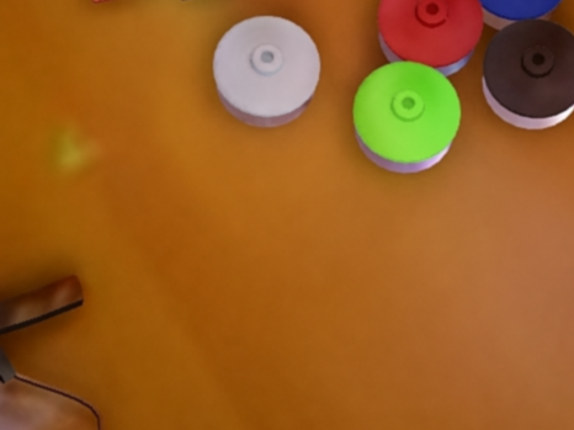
Query: How far is the red plastic disc located at 450,26 from me, looking through this camera?
A. 1.19 meters
B. 0.40 meters
C. 0.69 meters
Result: C.
